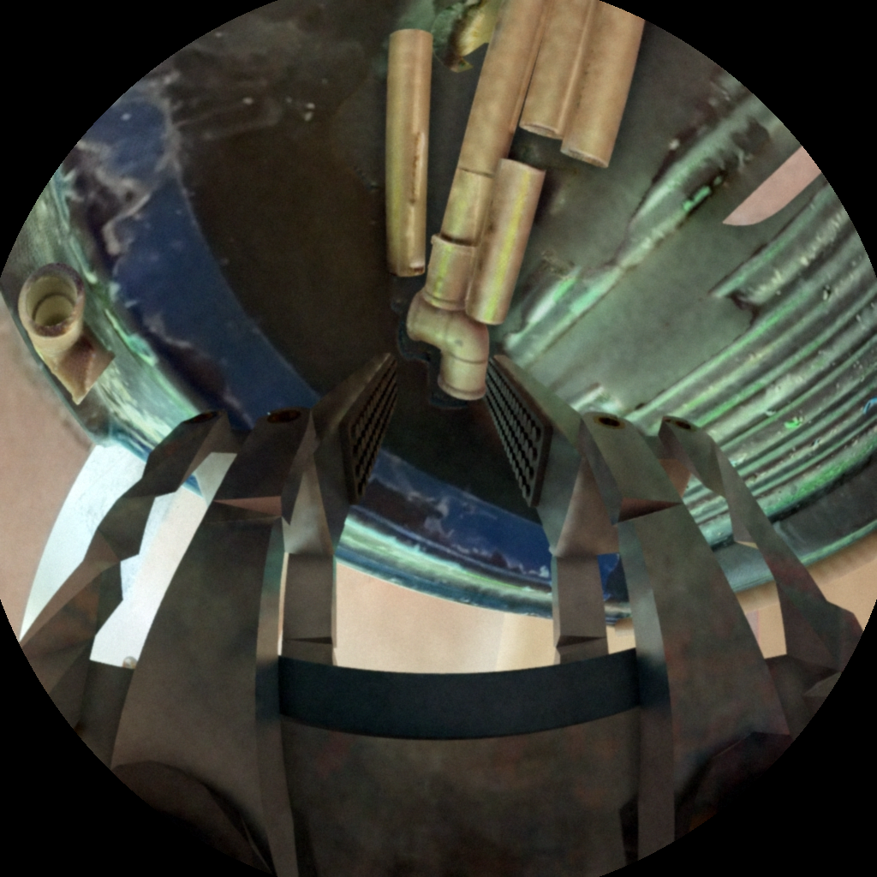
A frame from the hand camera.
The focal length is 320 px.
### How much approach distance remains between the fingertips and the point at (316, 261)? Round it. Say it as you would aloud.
Two centimetres.

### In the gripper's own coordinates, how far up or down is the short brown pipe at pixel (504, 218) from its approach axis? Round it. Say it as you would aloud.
Up seven centimetres.

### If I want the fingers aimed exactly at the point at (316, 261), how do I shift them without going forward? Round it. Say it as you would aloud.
Left six centimetres and up five centimetres.

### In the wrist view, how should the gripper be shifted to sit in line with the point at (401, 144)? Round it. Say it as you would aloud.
Left two centimetres and up eleven centimetres.

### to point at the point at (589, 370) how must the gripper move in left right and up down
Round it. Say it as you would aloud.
Right eight centimetres and up zero centimetres.

